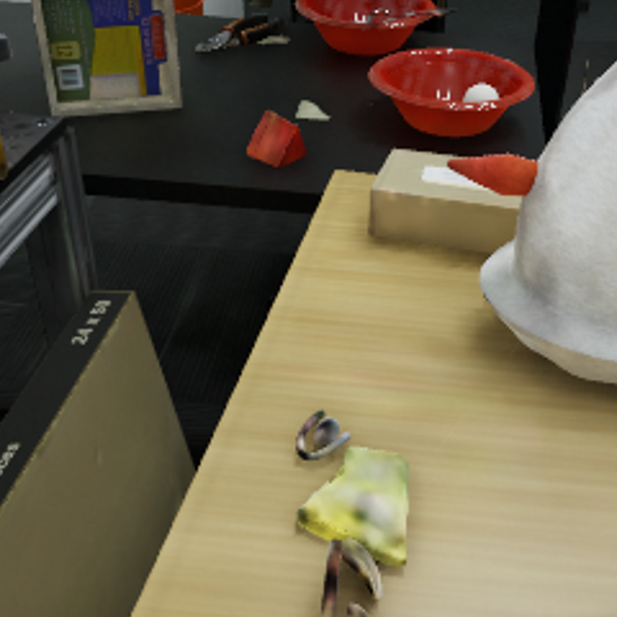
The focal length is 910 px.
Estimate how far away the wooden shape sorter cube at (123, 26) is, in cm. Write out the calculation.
Physical size ~ 13.8 cm
Edge pixels: (36, 34), (174, 22)
Size in pixels = sqrt((174 - 36)**2 + (34 - 22)**2) = 139 px
Depth = focal length * physical size / size in pixels = 910 * 13.8 / 139 = 90.3 cm
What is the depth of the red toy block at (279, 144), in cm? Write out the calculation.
Physical size ~ 5.1 cm
Edge pixels: (254, 130), (300, 156)
Size in pixels = sqrt((300 - 254)**2 + (156 - 130)**2) = 53 px
Depth = focal length * physical size / size in pixels = 910 * 5.1 / 53 = 87.6 cm
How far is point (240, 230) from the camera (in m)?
2.33
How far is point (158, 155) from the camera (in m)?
0.91
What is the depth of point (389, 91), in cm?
93.0
